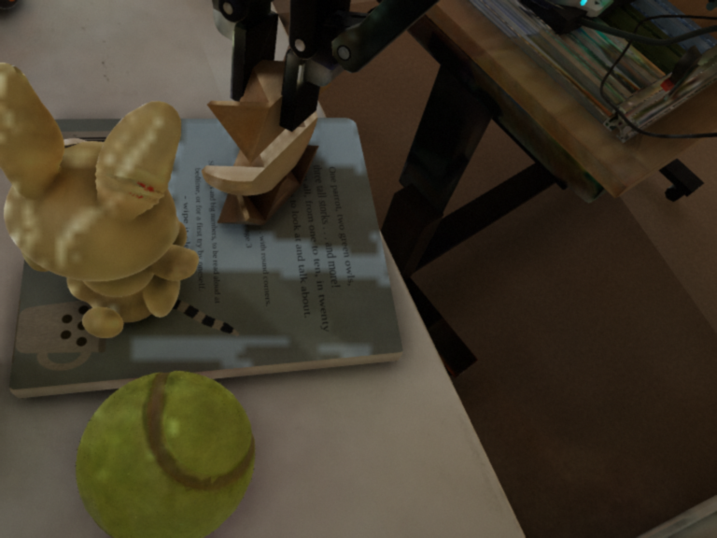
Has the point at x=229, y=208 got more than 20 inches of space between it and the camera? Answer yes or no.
no

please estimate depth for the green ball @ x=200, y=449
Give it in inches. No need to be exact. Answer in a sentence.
Relative to the camera, the green ball @ x=200, y=449 sits at a depth of 7 inches.

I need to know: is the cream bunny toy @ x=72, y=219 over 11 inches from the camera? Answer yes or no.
no

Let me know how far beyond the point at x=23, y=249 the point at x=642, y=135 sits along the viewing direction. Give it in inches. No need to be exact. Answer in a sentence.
How much farther the point at x=642, y=135 is than the point at x=23, y=249 from the camera: 22 inches.

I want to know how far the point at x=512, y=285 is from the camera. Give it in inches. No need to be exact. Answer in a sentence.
Relative to the camera, the point at x=512, y=285 sits at a depth of 64 inches.

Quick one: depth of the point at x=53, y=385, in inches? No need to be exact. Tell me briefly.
The point at x=53, y=385 sits 10 inches from the camera.

